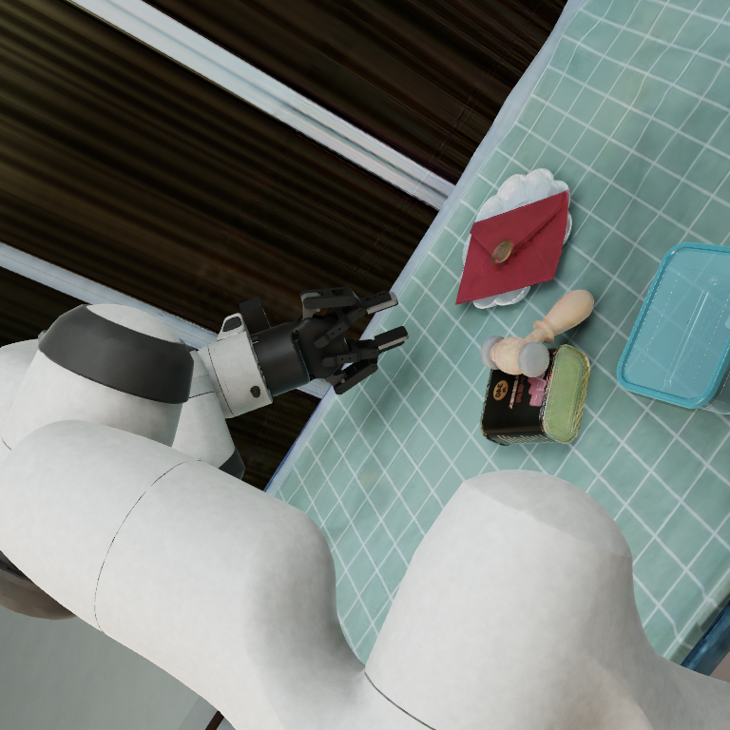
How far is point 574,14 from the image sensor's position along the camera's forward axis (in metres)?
1.30

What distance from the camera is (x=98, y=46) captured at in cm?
152.1

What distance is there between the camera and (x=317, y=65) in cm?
159.1

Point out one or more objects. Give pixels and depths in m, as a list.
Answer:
- blue lid [678, 344]: 0.903 m
- red envelope [487, 273]: 1.234 m
- wooden toy hammer [510, 351]: 1.035 m

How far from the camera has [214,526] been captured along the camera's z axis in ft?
1.80

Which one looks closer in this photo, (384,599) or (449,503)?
(449,503)

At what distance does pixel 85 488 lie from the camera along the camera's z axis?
1.865 ft

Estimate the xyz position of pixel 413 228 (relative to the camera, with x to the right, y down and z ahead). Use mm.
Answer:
(85, -240, 1851)

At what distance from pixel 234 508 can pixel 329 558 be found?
2.43 inches

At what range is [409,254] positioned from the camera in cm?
190.1

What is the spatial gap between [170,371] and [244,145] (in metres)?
1.06

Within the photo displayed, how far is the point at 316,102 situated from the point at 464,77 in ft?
0.79

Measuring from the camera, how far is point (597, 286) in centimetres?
109.7

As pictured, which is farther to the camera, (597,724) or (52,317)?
(52,317)

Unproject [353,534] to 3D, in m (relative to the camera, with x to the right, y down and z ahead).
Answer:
(-0.015, 0.209, 1.294)

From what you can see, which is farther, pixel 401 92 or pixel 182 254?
pixel 182 254

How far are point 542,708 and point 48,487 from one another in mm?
285

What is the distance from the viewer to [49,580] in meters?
0.57
